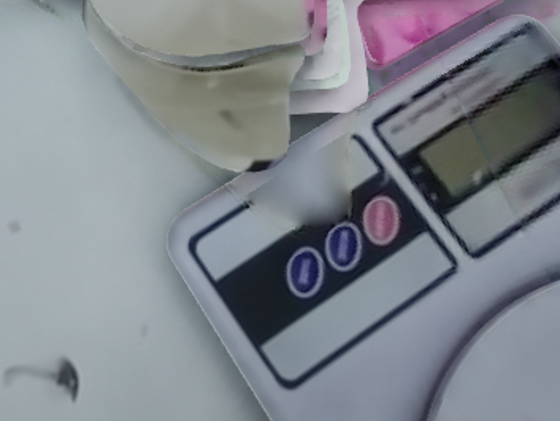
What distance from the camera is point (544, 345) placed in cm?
23.1

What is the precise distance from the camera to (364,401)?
23.5cm

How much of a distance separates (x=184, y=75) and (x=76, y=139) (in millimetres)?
59

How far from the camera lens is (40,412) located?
25.2 centimetres

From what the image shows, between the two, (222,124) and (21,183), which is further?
(21,183)

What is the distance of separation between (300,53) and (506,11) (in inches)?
4.09

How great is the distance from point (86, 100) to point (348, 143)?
0.093 m

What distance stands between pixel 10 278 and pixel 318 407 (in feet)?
0.361

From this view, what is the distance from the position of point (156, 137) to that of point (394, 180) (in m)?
0.084

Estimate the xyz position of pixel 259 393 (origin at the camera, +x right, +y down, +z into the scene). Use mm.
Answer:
(-6, 55, 238)

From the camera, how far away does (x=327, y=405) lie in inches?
9.22

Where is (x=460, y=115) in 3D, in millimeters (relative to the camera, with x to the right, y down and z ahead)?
(60, -31, 259)

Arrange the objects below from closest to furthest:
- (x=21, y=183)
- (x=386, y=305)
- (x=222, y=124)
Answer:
1. (x=222, y=124)
2. (x=386, y=305)
3. (x=21, y=183)

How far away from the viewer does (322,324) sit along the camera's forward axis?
0.240 meters

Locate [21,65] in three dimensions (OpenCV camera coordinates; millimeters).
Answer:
(-92, -51, 273)

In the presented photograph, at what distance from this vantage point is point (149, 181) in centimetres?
26.9

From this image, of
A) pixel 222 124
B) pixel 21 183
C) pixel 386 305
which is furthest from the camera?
pixel 21 183

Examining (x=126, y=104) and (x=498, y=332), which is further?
(x=126, y=104)

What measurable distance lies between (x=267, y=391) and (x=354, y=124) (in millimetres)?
90

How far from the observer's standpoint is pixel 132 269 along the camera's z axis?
0.263 metres

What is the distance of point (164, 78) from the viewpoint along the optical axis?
232 millimetres

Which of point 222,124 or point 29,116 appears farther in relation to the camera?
point 29,116

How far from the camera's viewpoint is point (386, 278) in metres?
0.245
